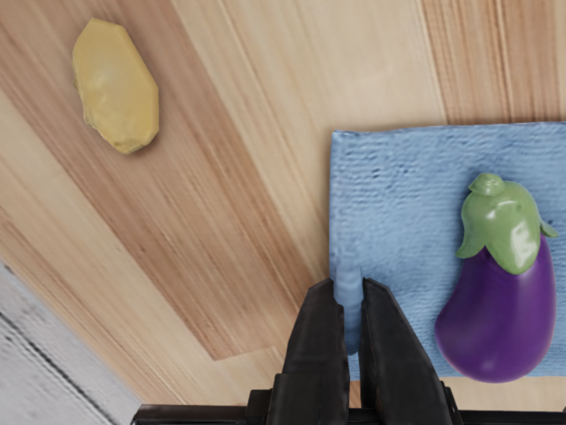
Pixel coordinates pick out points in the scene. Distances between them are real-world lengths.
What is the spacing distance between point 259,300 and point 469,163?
92mm

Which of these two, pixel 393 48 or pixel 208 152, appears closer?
pixel 393 48

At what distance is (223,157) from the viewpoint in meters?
0.102

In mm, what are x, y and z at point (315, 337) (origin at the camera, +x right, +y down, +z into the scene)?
(9, 32, 81)

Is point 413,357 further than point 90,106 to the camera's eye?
No

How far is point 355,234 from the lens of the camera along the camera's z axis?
3.70 inches

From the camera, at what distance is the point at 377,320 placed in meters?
0.082

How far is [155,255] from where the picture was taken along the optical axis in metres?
0.126

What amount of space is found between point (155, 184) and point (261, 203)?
3.6 centimetres

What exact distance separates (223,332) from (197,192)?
2.57 inches

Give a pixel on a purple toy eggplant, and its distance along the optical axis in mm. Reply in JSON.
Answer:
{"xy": [505, 316], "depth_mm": 85}

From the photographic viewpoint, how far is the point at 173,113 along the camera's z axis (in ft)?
0.323

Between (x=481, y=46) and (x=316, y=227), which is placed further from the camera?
(x=316, y=227)

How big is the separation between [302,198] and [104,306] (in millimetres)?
98

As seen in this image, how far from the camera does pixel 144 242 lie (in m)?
0.124

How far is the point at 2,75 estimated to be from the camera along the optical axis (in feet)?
0.339

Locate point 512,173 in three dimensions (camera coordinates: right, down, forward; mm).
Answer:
(68, -12, 80)

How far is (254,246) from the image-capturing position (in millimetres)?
116
